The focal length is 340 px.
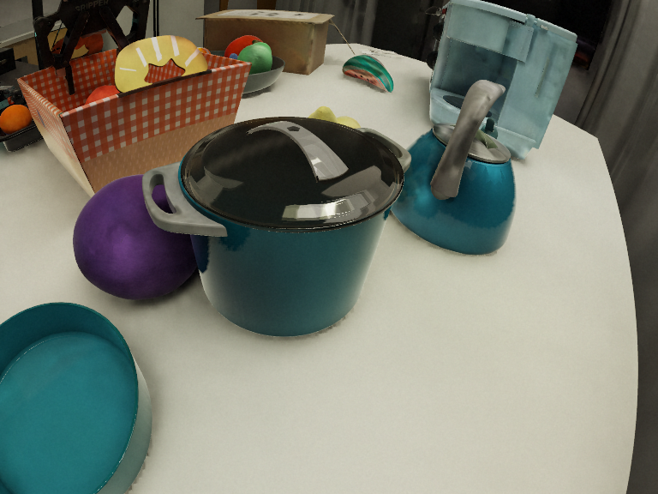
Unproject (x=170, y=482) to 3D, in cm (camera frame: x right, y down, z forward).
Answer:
(-7.1, 10.6, 11.7)

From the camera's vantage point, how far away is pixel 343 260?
15.2 centimetres

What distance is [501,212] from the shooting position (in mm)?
246

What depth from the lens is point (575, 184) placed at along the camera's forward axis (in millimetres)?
435

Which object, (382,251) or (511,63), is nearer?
(382,251)

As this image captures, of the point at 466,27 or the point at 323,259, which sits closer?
the point at 323,259

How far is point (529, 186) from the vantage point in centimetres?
39.0

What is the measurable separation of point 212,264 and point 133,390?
79 mm

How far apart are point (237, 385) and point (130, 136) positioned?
7.74 inches

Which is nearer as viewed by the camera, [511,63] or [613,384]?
[613,384]

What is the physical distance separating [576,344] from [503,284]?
7.7cm

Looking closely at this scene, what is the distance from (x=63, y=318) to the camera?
0.491 feet

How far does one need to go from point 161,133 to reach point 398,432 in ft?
0.89

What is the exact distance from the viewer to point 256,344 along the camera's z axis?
7.16 inches

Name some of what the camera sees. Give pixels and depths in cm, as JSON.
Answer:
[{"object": "teal pot", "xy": [278, 277], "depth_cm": 14.7}, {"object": "green striped watermelon slice", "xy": [367, 70], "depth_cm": 59.5}]

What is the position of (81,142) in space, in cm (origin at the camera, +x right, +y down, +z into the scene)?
(-17.2, -7.2, 18.7)

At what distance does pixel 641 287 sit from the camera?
2.602 ft

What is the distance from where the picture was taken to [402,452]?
14.4cm
